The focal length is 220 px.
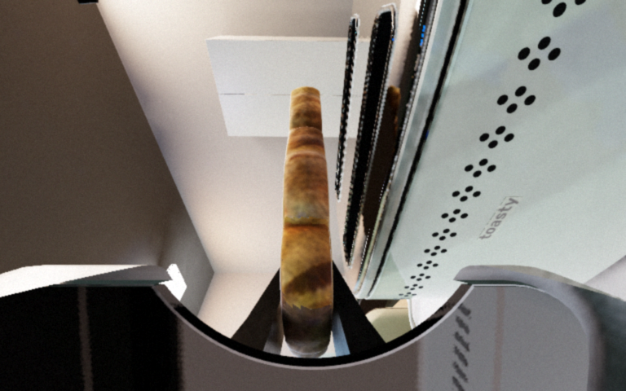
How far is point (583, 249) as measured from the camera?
14.0 centimetres

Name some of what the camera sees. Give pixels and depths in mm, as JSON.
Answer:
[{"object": "brown bread slice", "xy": [310, 326], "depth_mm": 85}]

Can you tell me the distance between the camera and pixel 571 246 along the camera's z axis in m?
0.138

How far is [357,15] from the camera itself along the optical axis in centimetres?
16.9

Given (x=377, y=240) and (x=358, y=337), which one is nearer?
(x=358, y=337)

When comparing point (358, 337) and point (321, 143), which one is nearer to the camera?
point (358, 337)

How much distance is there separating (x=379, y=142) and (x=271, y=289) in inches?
3.45

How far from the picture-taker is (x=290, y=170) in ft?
0.321

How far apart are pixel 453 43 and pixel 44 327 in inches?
4.35

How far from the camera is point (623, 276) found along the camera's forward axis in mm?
154

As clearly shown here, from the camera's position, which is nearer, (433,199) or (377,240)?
(433,199)

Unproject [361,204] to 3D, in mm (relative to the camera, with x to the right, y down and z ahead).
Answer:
(32, 6, 148)

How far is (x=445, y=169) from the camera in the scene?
104 mm

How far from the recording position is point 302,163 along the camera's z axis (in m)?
0.098

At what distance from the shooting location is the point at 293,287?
8.1cm

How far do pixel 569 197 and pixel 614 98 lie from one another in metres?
0.051

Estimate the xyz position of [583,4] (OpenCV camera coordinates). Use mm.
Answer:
(86, -61, 70)

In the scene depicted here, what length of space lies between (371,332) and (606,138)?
130 mm
